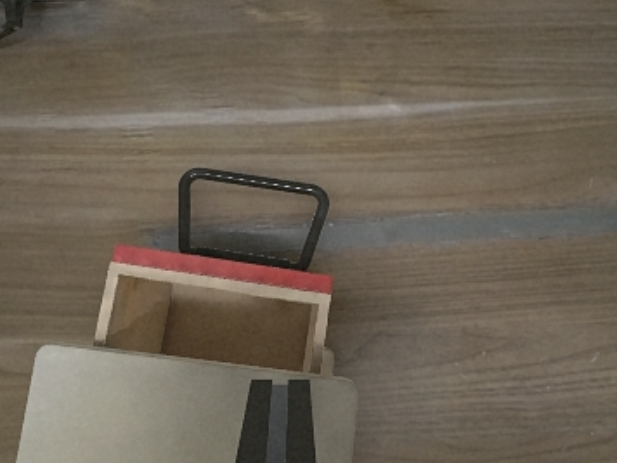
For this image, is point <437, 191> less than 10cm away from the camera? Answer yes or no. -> No
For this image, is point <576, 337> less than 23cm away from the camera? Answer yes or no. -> No
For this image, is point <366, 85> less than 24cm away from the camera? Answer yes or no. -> No
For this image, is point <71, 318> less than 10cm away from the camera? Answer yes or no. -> No
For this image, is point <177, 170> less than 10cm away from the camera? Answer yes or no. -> No
